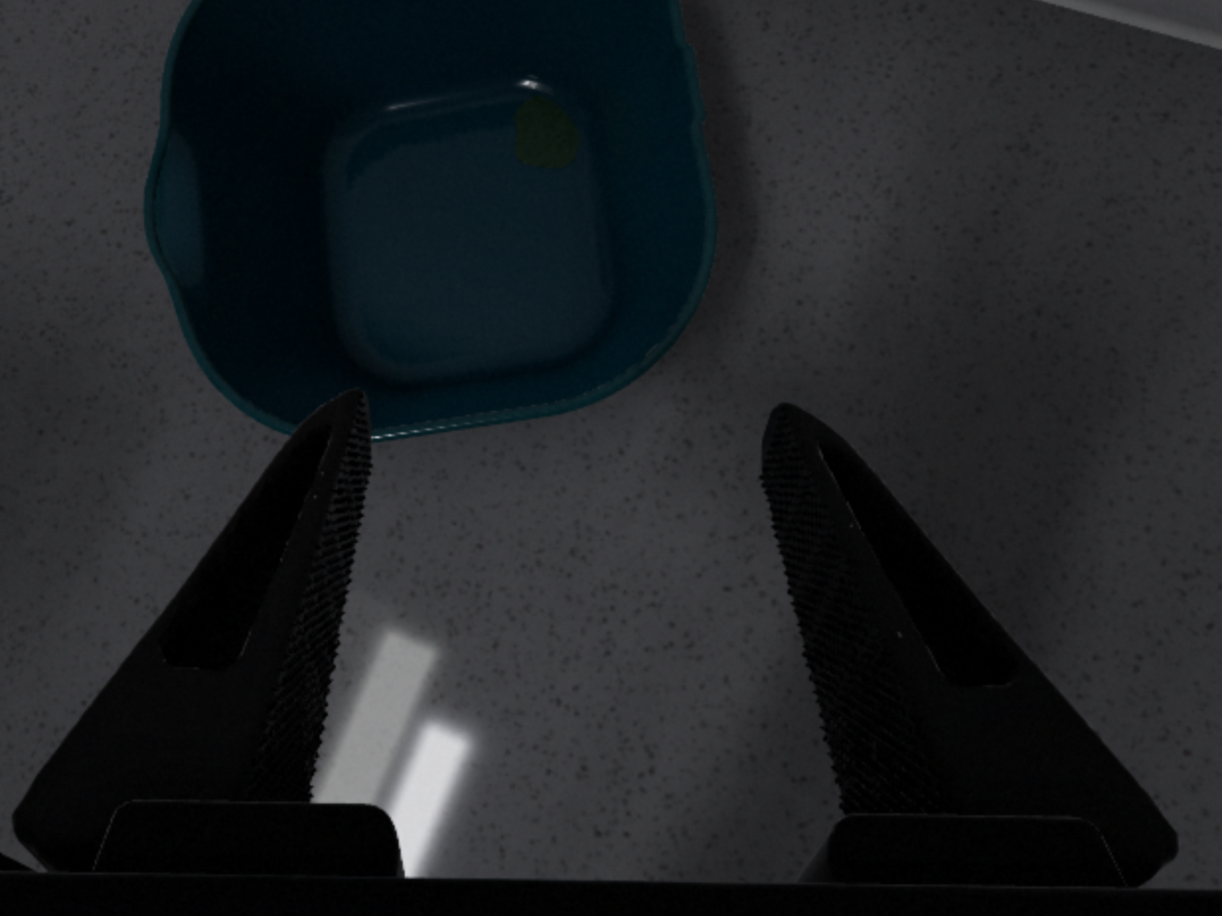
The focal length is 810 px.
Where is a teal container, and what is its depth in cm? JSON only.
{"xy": [464, 222], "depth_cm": 39.6}
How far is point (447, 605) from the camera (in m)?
0.373
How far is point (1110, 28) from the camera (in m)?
0.378
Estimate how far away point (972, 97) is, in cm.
38.1
